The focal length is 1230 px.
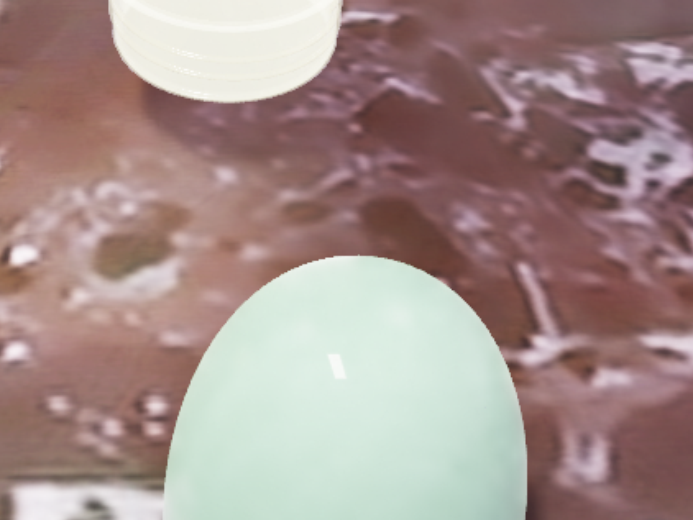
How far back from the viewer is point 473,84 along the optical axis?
29.4 cm

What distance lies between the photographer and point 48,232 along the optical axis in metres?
0.25

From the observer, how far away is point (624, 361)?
23.9 cm

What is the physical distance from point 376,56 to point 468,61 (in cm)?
2.2

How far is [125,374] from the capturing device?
229 mm

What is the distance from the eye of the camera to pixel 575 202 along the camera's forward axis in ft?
0.88

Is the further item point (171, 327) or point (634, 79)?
point (634, 79)

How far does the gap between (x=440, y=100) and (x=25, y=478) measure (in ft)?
0.44

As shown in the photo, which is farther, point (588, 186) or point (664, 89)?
point (664, 89)

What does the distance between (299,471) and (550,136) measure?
0.14 meters

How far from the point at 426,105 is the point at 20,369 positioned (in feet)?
0.38

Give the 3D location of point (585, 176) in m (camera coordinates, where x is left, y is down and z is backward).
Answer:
(-0.053, -0.019, -0.275)

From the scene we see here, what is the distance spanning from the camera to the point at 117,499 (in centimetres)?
21.1

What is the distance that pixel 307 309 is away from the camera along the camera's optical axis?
17.1 centimetres

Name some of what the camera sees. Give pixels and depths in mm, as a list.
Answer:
- green round dome cap (307, 405): 164 mm

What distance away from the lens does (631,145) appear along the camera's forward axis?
28.3 cm

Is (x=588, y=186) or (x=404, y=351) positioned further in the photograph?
(x=588, y=186)

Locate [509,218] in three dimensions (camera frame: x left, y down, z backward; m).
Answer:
(-0.035, -0.009, -0.264)
